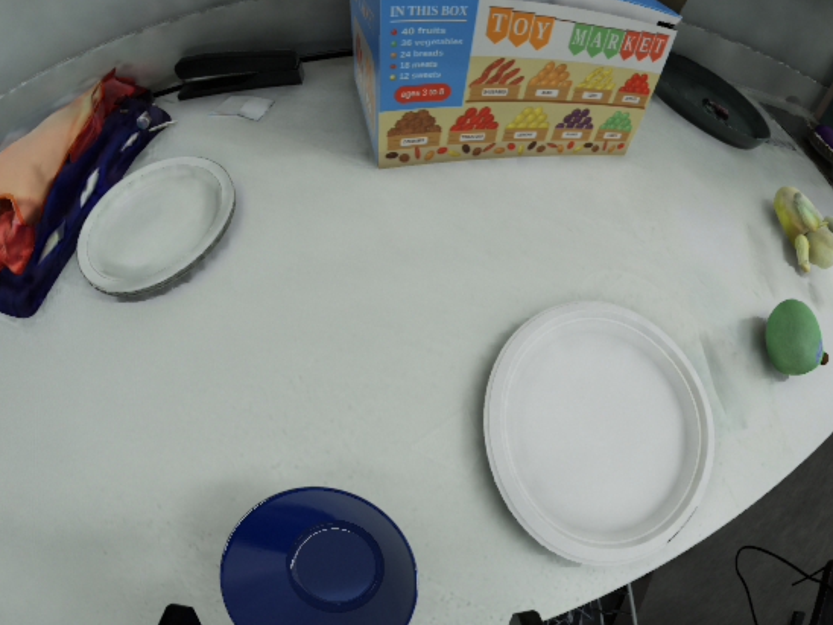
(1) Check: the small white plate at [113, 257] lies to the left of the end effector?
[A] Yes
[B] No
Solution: [A]
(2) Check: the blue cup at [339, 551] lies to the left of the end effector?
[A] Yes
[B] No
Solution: [A]
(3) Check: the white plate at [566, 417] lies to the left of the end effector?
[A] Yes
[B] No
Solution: [B]
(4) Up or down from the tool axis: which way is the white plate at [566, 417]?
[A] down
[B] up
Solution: [A]
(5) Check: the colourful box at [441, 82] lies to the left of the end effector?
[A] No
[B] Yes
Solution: [A]
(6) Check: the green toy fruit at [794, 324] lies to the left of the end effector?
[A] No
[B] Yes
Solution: [A]
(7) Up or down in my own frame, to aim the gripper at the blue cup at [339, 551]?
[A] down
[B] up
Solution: [A]
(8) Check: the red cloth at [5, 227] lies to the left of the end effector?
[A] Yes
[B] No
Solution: [A]
